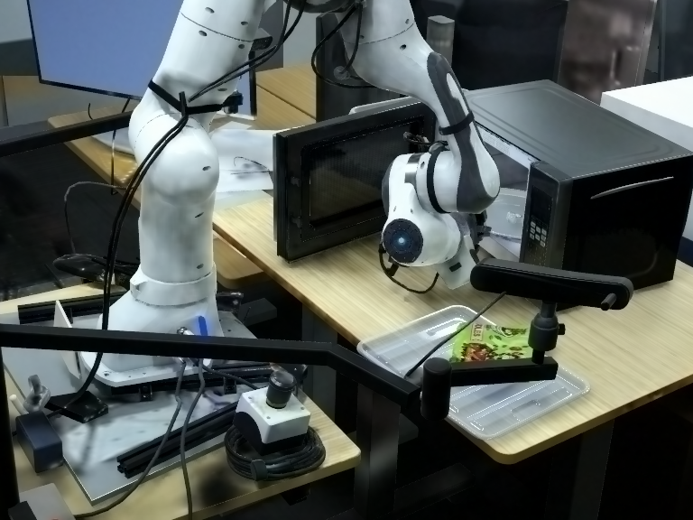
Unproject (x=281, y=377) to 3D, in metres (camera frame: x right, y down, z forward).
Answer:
(-0.088, 0.161, 1.528)

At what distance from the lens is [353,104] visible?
2.435 m

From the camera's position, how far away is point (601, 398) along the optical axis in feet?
5.506

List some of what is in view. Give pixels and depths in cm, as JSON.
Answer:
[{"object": "small dark box", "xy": [33, 428], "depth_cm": 156.8}, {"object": "stop button", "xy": [288, 423], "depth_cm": 153.2}]

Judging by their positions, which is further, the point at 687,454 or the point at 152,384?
the point at 687,454

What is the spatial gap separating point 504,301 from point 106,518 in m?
0.796

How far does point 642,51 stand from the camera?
3557mm

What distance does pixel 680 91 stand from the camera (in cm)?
255.3

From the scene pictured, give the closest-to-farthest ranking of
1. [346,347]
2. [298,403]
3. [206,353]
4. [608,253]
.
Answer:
1. [206,353]
2. [298,403]
3. [608,253]
4. [346,347]

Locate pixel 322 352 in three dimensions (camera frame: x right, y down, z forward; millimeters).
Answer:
(-27, 106, 1277)

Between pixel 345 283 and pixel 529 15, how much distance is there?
0.985 meters

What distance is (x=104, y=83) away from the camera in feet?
9.059

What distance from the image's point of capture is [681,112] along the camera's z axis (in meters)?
2.408

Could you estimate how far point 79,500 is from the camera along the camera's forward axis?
1.501 meters

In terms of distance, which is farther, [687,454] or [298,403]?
[687,454]

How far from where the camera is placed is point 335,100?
91.61 inches

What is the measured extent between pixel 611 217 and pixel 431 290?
0.337m

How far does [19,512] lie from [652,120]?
1594mm
